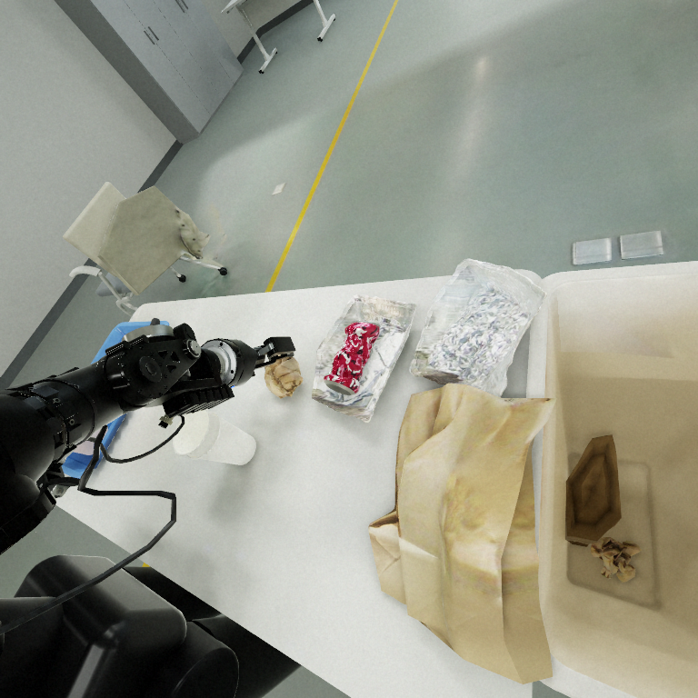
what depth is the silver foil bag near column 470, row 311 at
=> Approx. 0.553 m.
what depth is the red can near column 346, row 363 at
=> Approx. 0.559 m.
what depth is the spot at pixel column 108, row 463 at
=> Approx. 0.804 m.
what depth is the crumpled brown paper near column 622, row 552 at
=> Approx. 0.847 m.
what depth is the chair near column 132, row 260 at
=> Approx. 1.942 m.
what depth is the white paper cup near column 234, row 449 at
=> Approx. 0.575 m.
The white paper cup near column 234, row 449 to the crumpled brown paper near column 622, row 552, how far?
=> Approx. 0.975 m.
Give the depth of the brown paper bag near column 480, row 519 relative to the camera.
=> Approx. 0.342 m.
